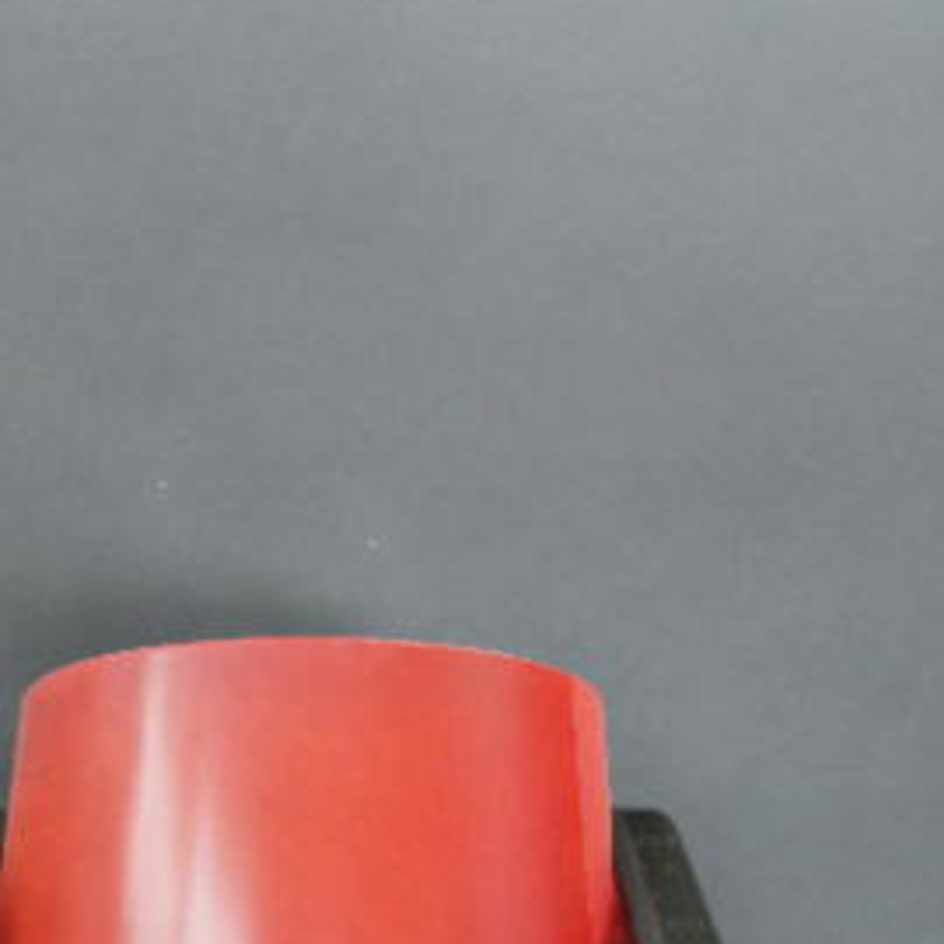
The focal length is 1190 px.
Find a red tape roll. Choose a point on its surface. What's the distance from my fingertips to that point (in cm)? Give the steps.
Where the fingertips would meet: pixel (318, 884), depth ~ 11.1 cm
Red tape roll: pixel (229, 760), depth ~ 8.2 cm
Forward = object depth - fingertip depth = 8.2 - 11.1 = -2.9 cm
Right of the fingertips ~ -0.4 cm
Down from the fingertips ~ -2.0 cm
Total distance = sqrt(forward**2 + right**2 + down**2) = sqrt((-2.9)**2 + (-0.4)**2 + (-2.0)**2) = 3.5 cm
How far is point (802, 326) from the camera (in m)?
0.169
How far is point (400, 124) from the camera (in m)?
0.184
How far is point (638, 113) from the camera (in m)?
0.185
